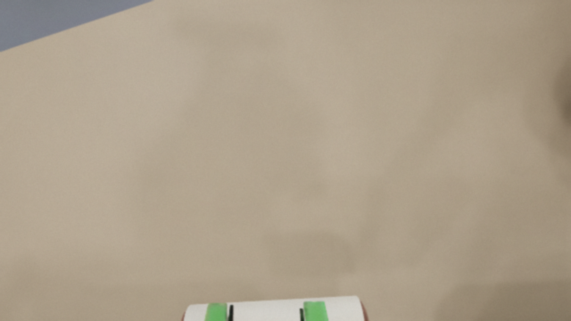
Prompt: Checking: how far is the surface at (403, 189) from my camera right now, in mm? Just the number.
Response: 358

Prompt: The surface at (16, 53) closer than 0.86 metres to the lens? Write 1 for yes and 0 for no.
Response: 1

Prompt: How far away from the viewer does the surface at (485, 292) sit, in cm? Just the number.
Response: 34.1

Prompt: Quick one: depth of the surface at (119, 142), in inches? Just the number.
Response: 14.3

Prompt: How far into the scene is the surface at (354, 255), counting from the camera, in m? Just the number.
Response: 0.345

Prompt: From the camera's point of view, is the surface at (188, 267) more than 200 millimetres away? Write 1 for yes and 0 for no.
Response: 1

